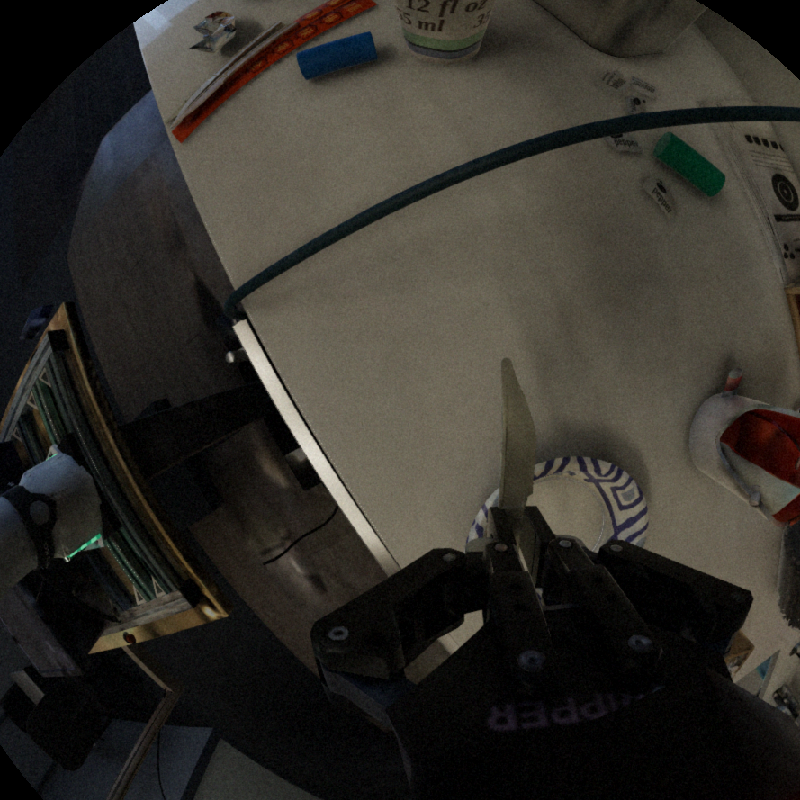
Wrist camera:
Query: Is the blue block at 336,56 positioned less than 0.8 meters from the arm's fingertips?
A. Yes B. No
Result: A
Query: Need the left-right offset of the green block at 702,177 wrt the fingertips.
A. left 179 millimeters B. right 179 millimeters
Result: B
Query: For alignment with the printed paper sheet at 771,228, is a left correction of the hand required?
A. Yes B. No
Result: B
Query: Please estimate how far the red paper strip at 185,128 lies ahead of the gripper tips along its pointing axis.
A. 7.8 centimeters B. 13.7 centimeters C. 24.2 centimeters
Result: A
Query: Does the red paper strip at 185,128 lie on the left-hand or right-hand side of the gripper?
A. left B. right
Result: A
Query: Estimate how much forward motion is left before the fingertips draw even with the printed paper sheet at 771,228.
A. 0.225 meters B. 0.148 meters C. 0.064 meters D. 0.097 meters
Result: D
